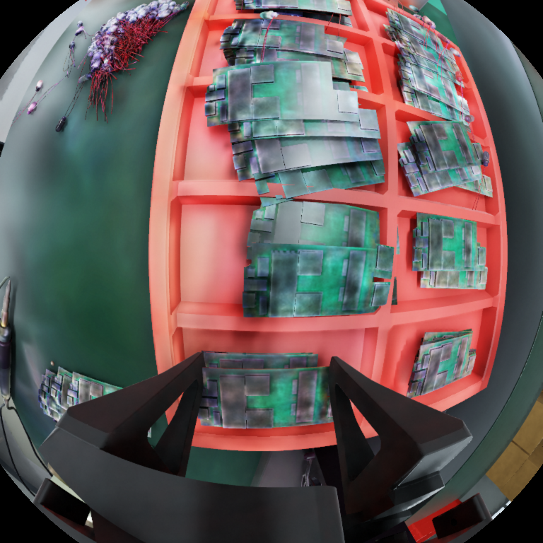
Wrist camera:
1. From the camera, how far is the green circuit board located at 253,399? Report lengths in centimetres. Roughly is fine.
About 11 centimetres from the camera.
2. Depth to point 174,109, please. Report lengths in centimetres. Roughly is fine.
Depth: 10 centimetres.
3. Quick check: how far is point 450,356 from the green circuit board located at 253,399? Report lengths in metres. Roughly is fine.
Around 0.14 metres, point to point.
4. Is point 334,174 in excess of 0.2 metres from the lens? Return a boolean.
false
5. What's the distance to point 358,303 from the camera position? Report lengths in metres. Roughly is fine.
Approximately 0.12 metres.
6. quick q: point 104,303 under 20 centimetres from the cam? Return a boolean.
true
